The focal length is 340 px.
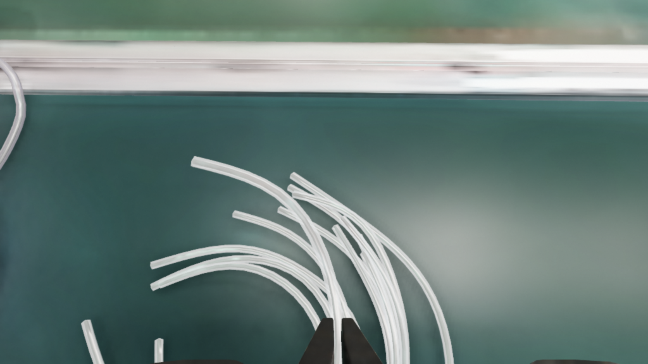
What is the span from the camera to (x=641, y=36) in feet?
0.842

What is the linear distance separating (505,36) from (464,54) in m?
0.054

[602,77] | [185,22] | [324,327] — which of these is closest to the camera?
[324,327]

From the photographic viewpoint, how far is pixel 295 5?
0.875ft

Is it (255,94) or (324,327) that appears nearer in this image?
(324,327)

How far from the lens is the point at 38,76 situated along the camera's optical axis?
0.773 ft

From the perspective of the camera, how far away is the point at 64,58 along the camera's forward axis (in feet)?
0.783

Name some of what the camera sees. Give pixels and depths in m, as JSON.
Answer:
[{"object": "long white strand", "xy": [310, 230], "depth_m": 0.138}, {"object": "aluminium rail", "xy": [557, 78], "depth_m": 0.229}]

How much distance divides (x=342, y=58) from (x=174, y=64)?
0.389 feet

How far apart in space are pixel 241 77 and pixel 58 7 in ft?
0.566

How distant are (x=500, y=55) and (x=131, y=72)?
0.255 m

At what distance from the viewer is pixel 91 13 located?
268 millimetres

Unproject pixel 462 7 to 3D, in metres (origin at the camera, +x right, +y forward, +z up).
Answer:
(0.108, 0.264, 0.136)

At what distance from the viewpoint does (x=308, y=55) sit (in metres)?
0.235

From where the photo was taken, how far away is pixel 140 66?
0.788ft

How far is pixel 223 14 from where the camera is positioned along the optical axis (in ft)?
0.873

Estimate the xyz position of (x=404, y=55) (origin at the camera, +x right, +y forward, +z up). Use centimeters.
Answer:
(5.5, 23.4, 8.7)

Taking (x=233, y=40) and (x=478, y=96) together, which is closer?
(x=478, y=96)
